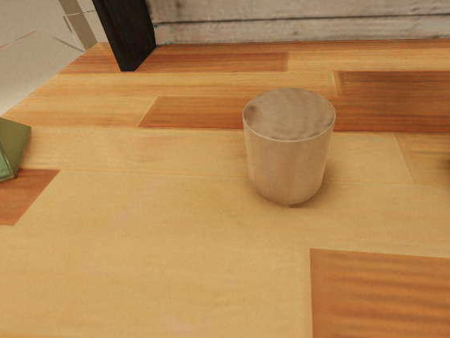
Determine the physical width of the cylinder at 280,145.
A: 48 mm
B: 26 mm
B
Where along the depth axis is the cylinder at 280,145, counting from the camera?
A: 68 mm
B: 124 mm
A
Measure the cylinder at 280,145 for me, longest side.
A: 21 mm
B: 75 mm
C: 40 mm
C
